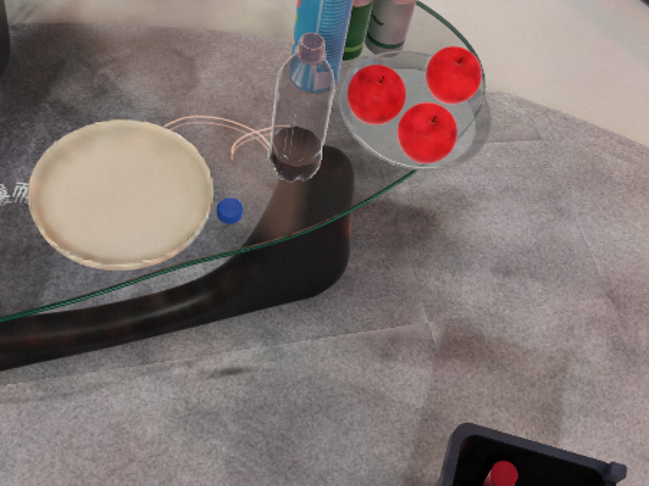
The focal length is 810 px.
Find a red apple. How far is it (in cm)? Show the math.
Pixel: (418, 138)
Endpoints: (427, 102), (427, 163)
Span in pixels = 163 - 102 = 61 px
True span: about 7.8 cm
Depth = focal length * true span / span in pixels = 810 * 7.8 / 61 = 103.6 cm
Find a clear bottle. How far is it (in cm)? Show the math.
Pixel: (304, 79)
Endpoints: (274, 104), (330, 111)
Span in pixels = sqrt((330 - 274)^2 + (111 - 104)^2) = 56 px
True span: about 6.2 cm
Depth = focal length * true span / span in pixels = 810 * 6.2 / 56 = 89.7 cm
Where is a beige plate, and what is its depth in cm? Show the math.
Pixel: (144, 220)
Endpoints: (27, 194), (212, 194)
Span in pixels = 212 - 27 = 185 px
True span: about 19.8 cm
Depth = focal length * true span / span in pixels = 810 * 19.8 / 185 = 86.7 cm
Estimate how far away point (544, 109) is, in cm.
171.4
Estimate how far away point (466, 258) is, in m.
1.451
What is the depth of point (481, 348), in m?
1.351
